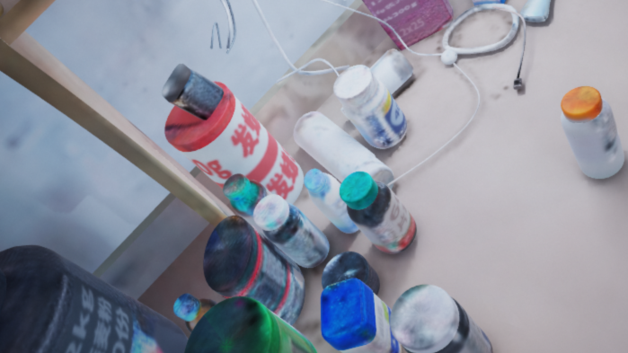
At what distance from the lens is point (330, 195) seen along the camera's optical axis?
0.74 meters

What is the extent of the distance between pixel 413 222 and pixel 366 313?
151 mm

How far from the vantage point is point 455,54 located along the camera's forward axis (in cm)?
85.7

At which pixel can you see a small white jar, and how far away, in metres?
[386,116], 0.799 metres

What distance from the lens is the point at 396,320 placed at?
1.888 ft

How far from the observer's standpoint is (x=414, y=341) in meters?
0.56

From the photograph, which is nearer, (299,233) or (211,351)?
(211,351)

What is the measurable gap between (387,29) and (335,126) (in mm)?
159

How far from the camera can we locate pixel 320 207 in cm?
75.2

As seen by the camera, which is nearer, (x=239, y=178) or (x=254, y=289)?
(x=254, y=289)

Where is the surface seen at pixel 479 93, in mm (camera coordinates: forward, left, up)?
(802, -202, 101)

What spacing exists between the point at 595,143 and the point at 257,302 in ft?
1.14

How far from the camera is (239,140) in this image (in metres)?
0.78

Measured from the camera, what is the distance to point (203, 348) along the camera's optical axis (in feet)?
1.91

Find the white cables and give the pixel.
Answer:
[450, 57]

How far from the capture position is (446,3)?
0.90 m

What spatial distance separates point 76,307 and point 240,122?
0.27m

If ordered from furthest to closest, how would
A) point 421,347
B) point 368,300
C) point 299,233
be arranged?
1. point 299,233
2. point 368,300
3. point 421,347

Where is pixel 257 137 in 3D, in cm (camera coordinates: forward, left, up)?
(80.5, 6.9, 4.7)

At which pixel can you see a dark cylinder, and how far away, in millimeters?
[195, 85], 734 millimeters
